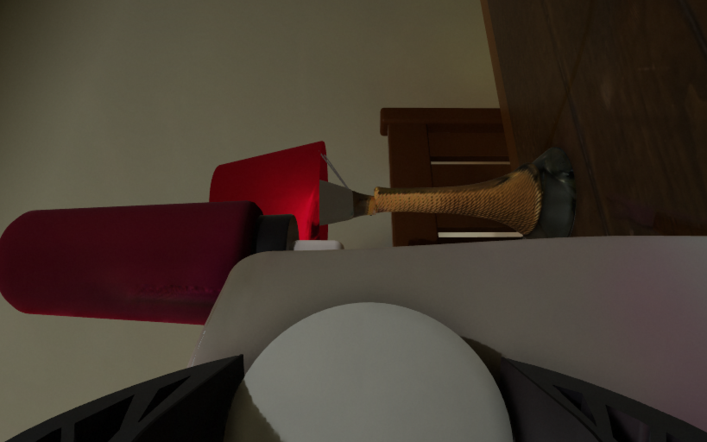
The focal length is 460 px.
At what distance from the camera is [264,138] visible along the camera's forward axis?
1.571m

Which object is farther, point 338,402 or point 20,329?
point 20,329

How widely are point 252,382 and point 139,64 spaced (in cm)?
188.6

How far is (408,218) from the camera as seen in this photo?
2.657ft

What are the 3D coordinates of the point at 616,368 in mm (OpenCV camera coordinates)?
(76, 43, 129)

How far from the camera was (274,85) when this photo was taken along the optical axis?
1.675 metres

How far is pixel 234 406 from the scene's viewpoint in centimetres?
10.3

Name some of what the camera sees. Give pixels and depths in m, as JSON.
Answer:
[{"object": "rope wrapped lamp", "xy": [541, 201], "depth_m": 0.594}, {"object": "red thread cone", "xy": [203, 238], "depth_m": 0.172}]

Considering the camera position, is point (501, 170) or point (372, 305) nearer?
point (372, 305)

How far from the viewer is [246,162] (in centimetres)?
60.2

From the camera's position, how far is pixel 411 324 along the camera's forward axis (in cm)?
11.3

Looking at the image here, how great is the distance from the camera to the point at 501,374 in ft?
0.373

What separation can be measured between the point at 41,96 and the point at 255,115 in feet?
2.440

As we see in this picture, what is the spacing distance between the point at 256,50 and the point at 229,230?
1.735m

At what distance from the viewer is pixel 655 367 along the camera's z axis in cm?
12.9

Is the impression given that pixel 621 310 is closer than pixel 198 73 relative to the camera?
Yes

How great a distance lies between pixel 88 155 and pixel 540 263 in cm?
168.5

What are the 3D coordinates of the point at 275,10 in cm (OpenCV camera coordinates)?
(-30.5, -83.2, 185.0)
